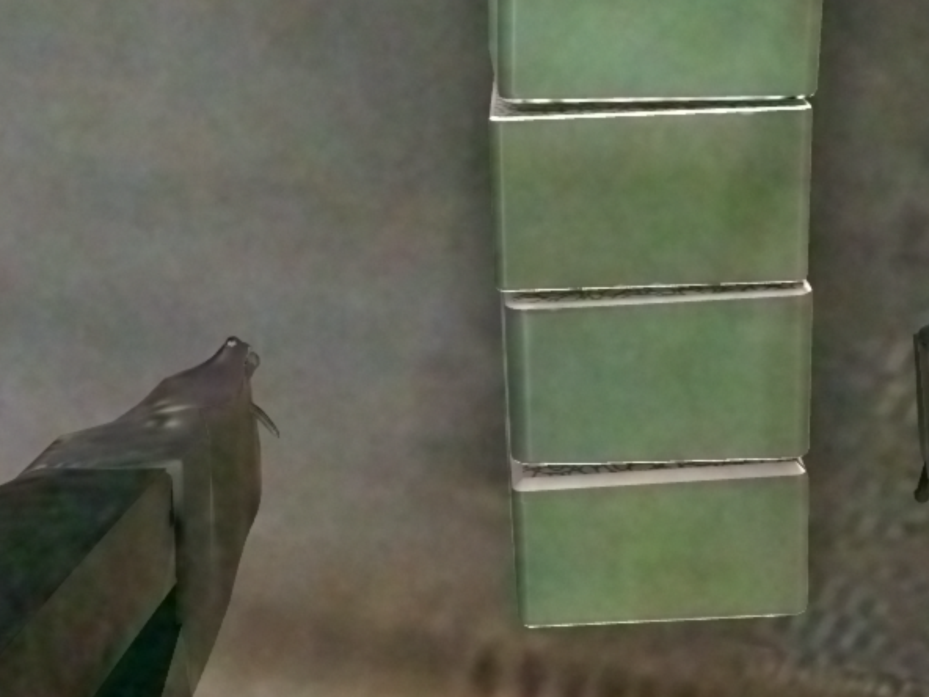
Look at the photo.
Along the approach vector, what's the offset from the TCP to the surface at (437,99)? 62 millimeters
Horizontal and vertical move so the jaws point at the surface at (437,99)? left by 16 millimeters; up by 5 millimeters
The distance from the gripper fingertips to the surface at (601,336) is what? 22 millimeters
